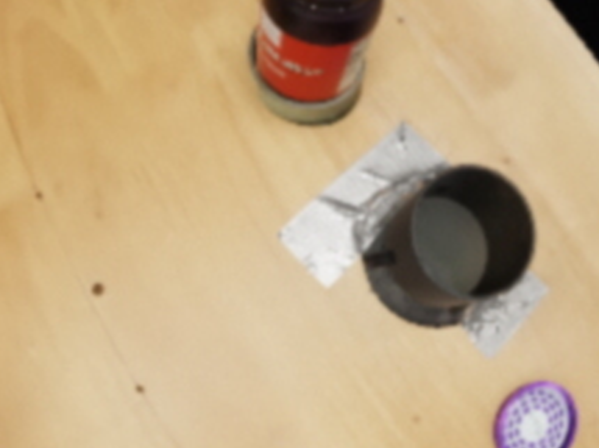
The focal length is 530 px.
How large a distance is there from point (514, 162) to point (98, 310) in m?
0.31

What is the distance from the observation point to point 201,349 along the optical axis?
325 millimetres

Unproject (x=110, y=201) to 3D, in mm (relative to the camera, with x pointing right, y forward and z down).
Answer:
(-128, 338, -13)

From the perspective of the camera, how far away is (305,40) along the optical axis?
0.27 m

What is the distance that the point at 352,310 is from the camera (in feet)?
1.11

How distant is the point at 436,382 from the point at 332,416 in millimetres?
72

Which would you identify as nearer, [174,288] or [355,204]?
[174,288]

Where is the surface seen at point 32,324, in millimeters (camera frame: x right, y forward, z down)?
(-178, 317, 70)

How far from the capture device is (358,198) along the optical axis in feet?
1.16

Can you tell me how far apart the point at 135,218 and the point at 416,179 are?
19.3 cm

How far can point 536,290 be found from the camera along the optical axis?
1.157ft

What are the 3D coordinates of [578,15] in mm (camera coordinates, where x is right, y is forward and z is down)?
(402, 637, -293)

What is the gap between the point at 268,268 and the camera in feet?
1.11

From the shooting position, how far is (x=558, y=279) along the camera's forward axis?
356 mm

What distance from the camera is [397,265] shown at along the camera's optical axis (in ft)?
1.05

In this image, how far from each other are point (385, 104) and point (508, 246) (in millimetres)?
135

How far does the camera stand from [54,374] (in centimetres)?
31.2

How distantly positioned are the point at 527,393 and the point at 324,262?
174 mm

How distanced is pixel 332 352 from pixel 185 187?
0.476 ft
